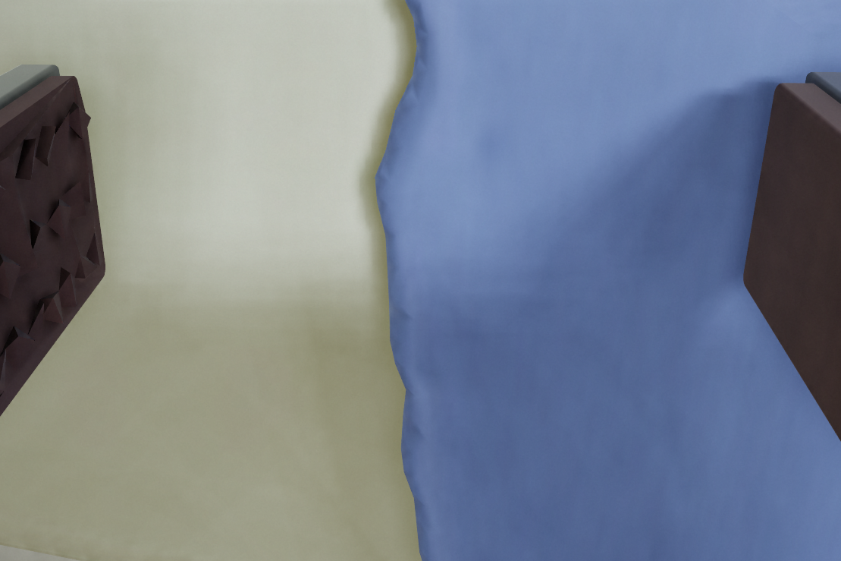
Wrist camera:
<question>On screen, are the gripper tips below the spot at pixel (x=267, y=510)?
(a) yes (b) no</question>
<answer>(b)</answer>
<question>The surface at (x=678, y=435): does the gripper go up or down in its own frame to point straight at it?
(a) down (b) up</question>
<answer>(a)</answer>
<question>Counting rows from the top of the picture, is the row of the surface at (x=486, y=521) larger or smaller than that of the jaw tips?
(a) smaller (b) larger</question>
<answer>(b)</answer>
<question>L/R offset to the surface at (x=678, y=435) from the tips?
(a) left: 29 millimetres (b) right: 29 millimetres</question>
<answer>(b)</answer>
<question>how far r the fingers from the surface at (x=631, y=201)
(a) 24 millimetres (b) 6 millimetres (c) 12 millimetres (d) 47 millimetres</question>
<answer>(a)</answer>
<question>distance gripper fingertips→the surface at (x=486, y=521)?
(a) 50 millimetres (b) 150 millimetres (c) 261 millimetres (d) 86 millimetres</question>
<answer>(a)</answer>
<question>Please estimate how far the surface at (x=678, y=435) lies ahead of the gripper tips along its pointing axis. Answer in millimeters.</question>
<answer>9 millimetres</answer>
